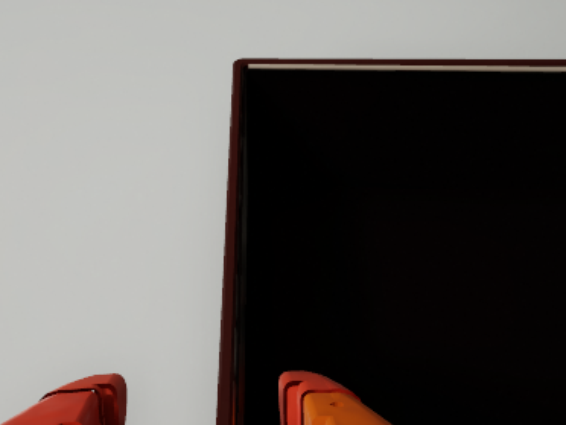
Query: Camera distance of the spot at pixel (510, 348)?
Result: About 11.7 cm
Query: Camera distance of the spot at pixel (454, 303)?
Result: About 12.2 cm
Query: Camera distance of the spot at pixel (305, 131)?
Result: About 12.0 cm
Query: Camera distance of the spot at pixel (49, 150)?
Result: About 14.8 cm
